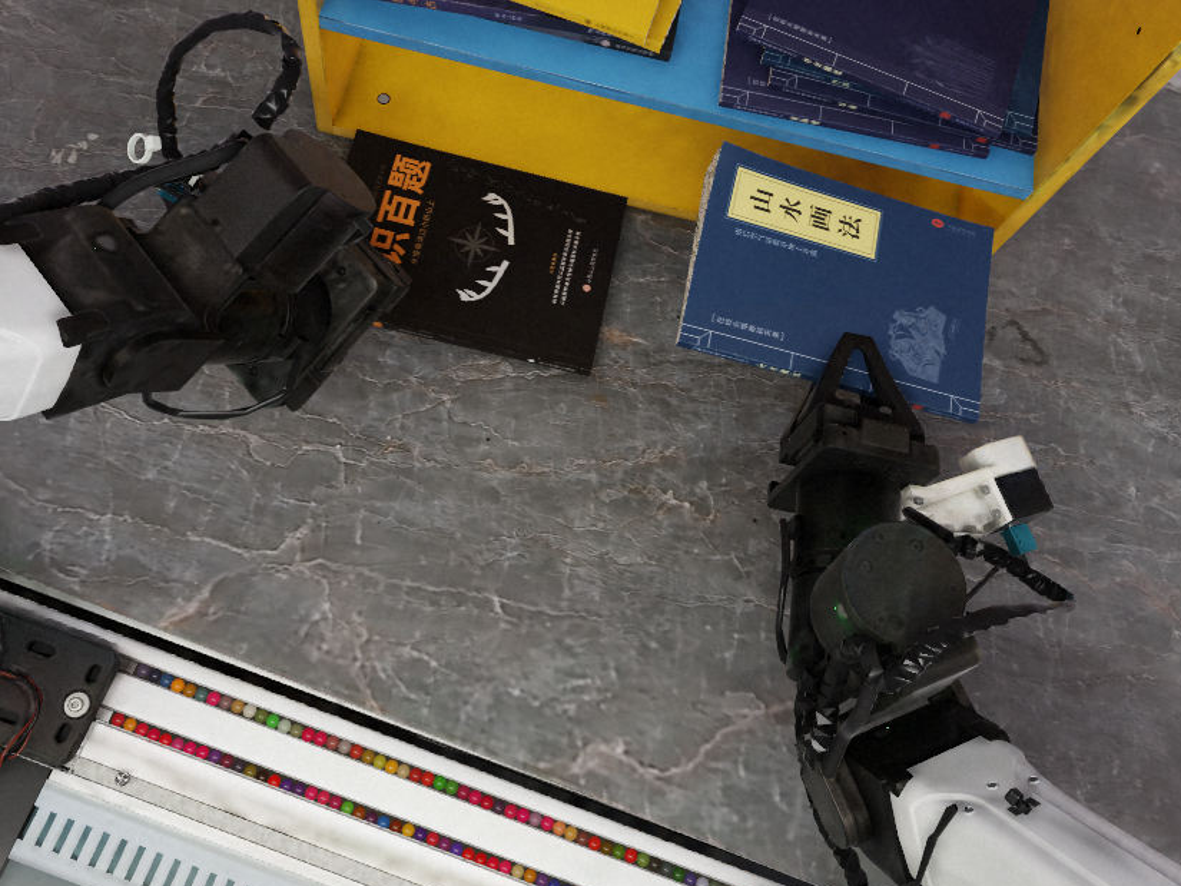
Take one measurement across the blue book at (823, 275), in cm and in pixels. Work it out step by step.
True size: about 18.7 cm
Edges: (693, 241), (985, 319)
Apparent size = sqrt((985 - 693)^2 + (319 - 241)^2) = 302 px
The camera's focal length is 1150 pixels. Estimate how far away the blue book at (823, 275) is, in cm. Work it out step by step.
Depth = focal length * true size / apparent size = 1150 * 18.7 / 302 = 71.2 cm
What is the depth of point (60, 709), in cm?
68.0
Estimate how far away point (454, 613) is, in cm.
74.3
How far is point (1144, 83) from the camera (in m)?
0.650
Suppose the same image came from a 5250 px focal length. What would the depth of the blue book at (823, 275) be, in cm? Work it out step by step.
Depth = focal length * true size / apparent size = 5250 * 18.7 / 302 = 325.1 cm
